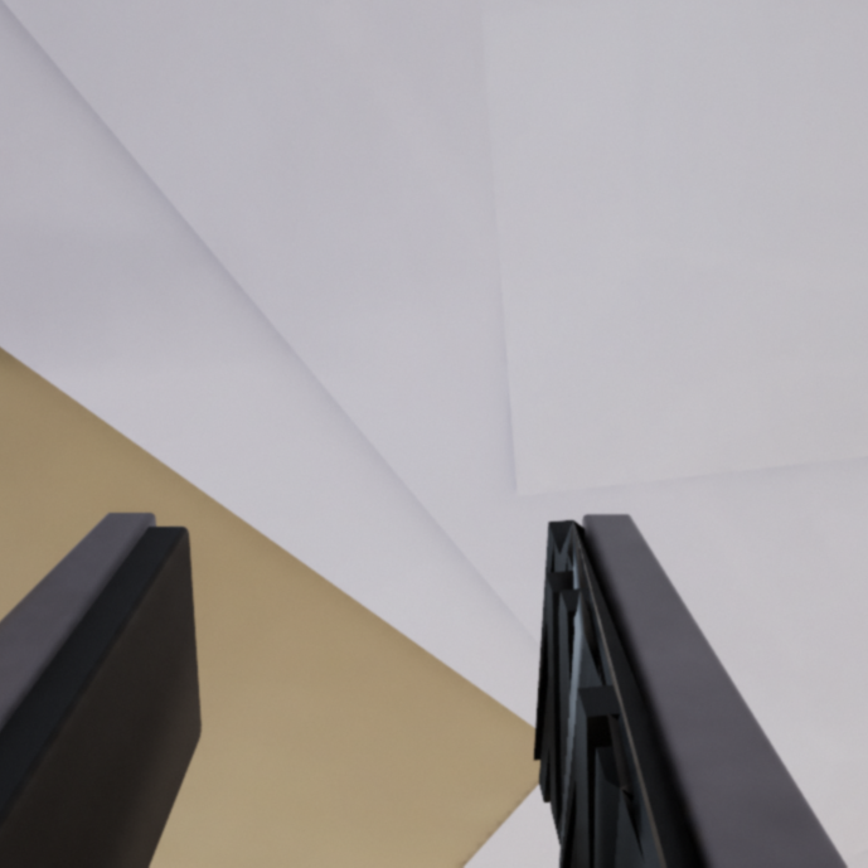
**How far should the hand move laterally to line up with the spot at pixel (421, 406) in inches? Tell me briefly.**
Just about 0.1 inches right.

**sideways offset the spot at pixel (208, 218) vs gripper
Answer in inches. Tell me briefly.**
Around 0.9 inches left.

**Does the TCP fall short of the spot at pixel (208, 218) after 1 inch along its heading? True or false?**
true

**What is the forward (approach-axis) distance from the jaw tips to the spot at pixel (421, 406) in inches? Tell me briefly.**
Something like 2.7 inches.

